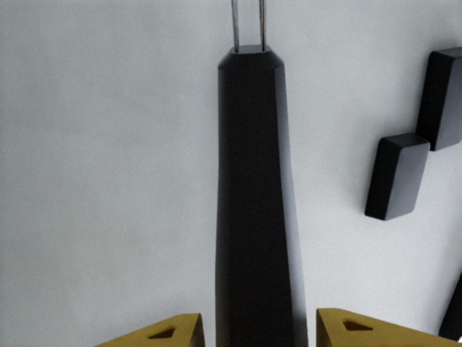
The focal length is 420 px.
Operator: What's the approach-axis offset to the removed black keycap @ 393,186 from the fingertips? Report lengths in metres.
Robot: 0.047m.
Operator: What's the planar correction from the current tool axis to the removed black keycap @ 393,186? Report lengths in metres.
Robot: 0.043m right, 0.012m up.
